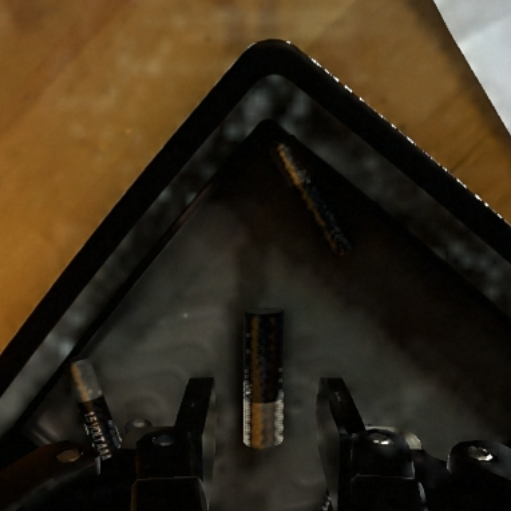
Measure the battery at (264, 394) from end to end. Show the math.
Real size ~ 4.8 cm
Edges: (264, 308), (264, 448)
Size in the image = 448 - 308 = 140 px
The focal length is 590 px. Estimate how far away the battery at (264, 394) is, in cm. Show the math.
Depth = focal length * real size / size in the image = 590 * 4.8 / 140 = 20.2 cm
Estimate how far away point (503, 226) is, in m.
0.153
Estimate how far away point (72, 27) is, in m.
0.189
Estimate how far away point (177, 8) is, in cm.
18.9
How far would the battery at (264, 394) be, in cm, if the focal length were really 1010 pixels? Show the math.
Depth = focal length * real size / size in the image = 1010 * 4.8 / 140 = 34.6 cm
